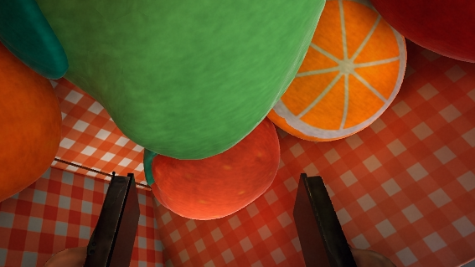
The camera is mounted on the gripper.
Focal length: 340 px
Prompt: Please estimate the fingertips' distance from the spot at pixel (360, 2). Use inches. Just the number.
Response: 3.1

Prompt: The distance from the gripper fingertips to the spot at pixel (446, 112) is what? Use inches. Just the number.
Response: 3.4

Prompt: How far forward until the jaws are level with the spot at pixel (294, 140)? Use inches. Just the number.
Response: 1.1

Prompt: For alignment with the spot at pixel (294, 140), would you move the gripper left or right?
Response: right

